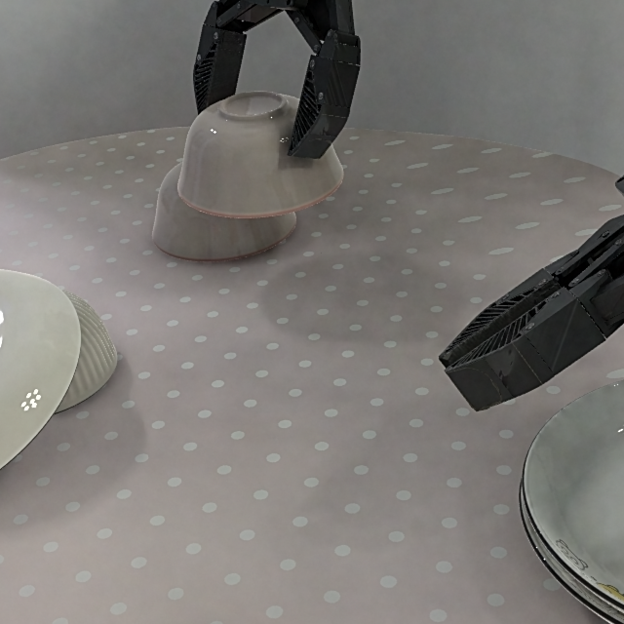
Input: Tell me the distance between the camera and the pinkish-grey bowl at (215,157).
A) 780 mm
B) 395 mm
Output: A)
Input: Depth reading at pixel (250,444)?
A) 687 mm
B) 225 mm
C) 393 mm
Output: A)
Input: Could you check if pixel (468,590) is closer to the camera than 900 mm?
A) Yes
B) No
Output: A)
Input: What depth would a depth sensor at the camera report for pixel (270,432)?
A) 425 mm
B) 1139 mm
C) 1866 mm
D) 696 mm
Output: D)
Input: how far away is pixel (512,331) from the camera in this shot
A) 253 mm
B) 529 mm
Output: B)
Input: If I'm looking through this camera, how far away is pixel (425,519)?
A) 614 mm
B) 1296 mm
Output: A)
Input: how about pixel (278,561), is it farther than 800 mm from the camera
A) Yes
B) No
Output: B)
